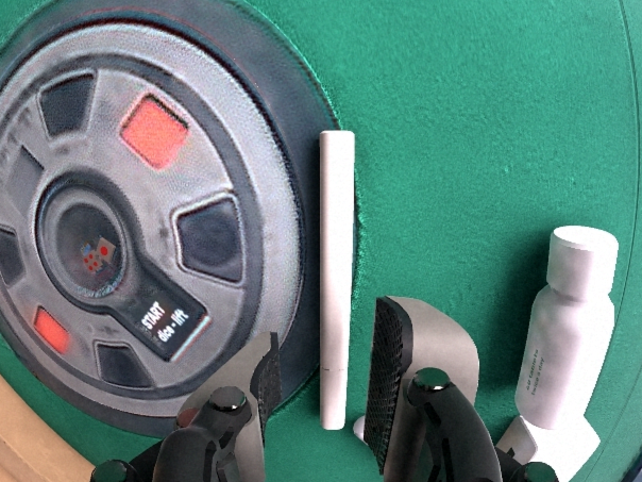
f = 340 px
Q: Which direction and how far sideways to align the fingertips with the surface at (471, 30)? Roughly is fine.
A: Right: 2 in.
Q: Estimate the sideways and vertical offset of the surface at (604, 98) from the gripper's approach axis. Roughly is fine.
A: Right: 5 in; up: 4 in.
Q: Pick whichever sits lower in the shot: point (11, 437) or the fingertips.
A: Point (11, 437).
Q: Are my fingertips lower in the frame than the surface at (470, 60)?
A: Yes.
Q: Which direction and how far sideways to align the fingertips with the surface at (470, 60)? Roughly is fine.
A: Right: 2 in.
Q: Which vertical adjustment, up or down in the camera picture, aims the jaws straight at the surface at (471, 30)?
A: Up.
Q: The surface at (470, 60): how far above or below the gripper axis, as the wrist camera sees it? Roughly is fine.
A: Up: 4 in.
